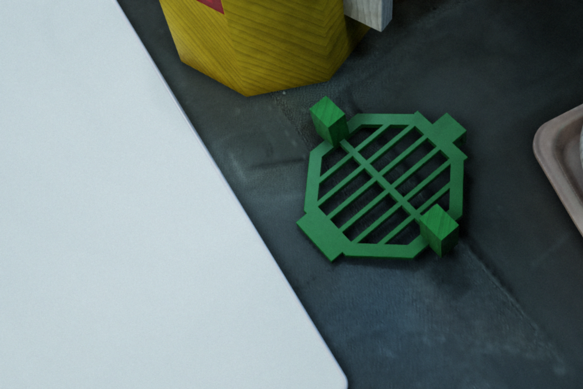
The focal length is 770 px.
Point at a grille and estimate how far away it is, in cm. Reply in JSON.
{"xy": [326, 120], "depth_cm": 40.3}
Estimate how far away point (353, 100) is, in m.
0.45
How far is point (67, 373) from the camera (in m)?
0.37
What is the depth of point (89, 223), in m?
0.41
